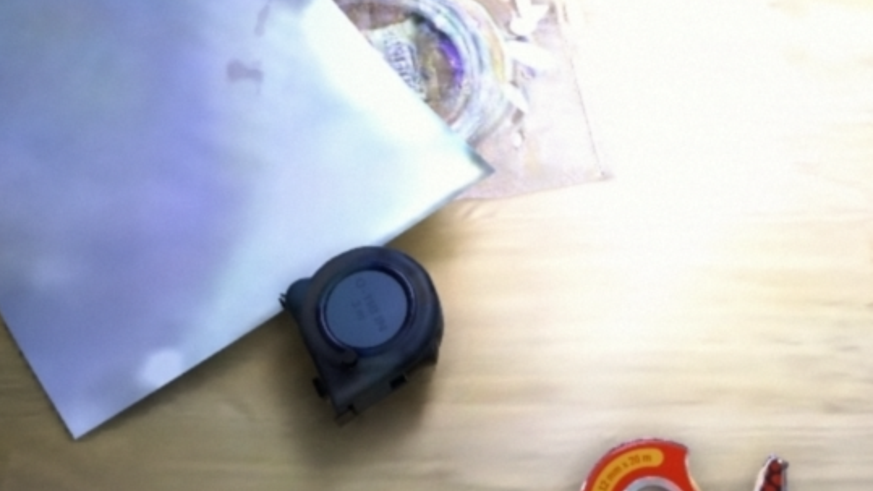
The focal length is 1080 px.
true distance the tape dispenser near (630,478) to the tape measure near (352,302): 136 mm
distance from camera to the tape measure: 453 mm
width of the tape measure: 58 mm
